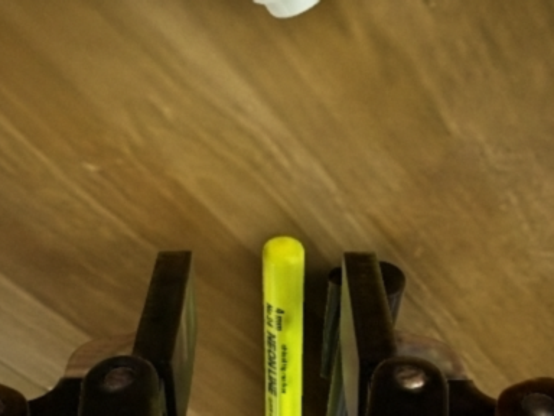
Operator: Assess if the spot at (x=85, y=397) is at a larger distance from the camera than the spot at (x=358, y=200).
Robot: no
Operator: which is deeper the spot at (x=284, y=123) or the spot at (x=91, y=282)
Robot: The spot at (x=91, y=282) is the more distant one.
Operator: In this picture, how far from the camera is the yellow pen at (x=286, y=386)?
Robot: Maybe 0.193 m.
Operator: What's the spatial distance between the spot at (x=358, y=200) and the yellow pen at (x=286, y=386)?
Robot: I'd say 0.057 m.
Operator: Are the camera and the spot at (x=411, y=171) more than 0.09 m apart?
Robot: yes
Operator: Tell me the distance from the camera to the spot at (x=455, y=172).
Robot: Close to 0.159 m.
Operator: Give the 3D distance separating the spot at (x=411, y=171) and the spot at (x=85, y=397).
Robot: Approximately 0.081 m.
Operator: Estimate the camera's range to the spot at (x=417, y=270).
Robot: About 0.180 m from the camera.
